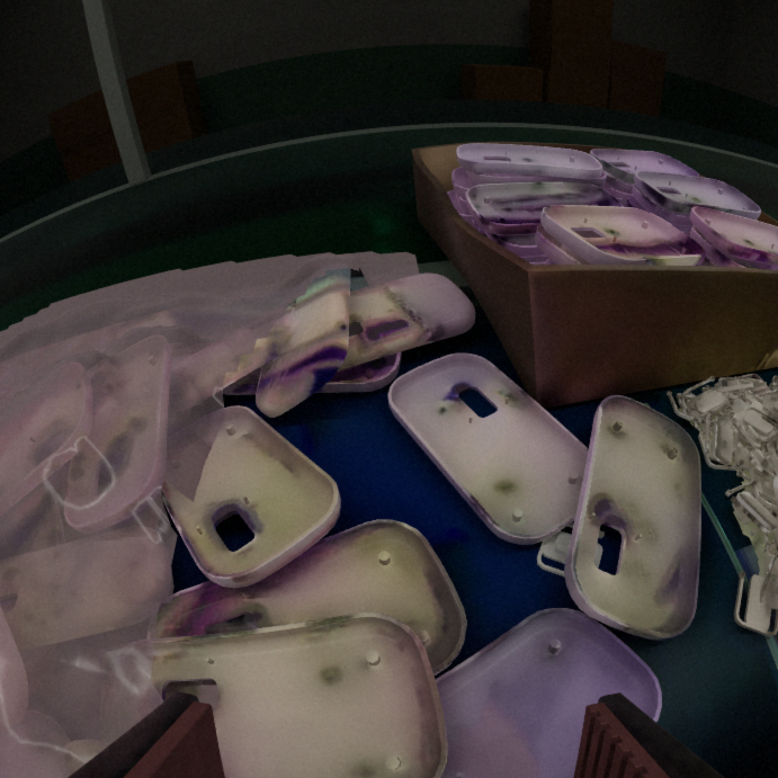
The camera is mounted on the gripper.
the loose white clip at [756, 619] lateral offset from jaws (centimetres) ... right: 11.5
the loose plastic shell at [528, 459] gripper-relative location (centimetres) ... right: 4.6, up: 5.1 and forward: 8.9
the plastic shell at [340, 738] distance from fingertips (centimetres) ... 3.0
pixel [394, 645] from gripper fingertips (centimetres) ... 3.7
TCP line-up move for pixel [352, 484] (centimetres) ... left: 1.7 and up: 4.3
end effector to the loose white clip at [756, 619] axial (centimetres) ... 4.1
